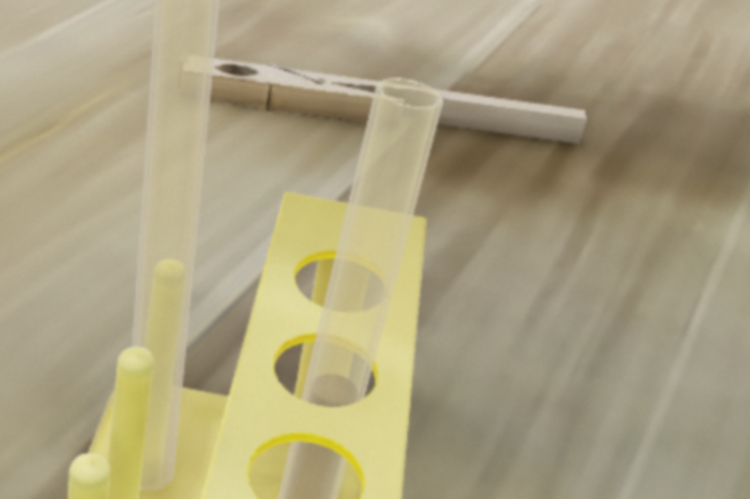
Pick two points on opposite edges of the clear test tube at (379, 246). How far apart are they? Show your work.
True size ~ 1.4 cm
Edges: (339, 236), (402, 252)
Size in the image = sqrt((402 - 339)**2 + (252 - 236)**2) = 65 px
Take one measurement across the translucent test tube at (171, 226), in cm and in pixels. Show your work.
True size ~ 1.3 cm
Edges: (140, 224), (197, 228)
Size in the image = sqrt((197 - 140)**2 + (228 - 224)**2) = 57 px
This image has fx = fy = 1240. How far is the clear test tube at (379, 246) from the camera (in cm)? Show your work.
Distance = focal length * true size / size in the image = 1240 * 1.4 / 65 = 26.7 cm
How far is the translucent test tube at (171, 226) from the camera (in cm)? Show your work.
Distance = focal length * true size / size in the image = 1240 * 1.3 / 57 = 28.3 cm
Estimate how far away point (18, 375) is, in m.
0.377
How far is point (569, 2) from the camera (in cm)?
69.3
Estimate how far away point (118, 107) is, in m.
0.522
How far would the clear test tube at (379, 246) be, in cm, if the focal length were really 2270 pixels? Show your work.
Distance = focal length * true size / size in the image = 2270 * 1.4 / 65 = 48.9 cm
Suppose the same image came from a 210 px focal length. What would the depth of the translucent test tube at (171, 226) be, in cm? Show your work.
Distance = focal length * true size / size in the image = 210 * 1.3 / 57 = 4.8 cm
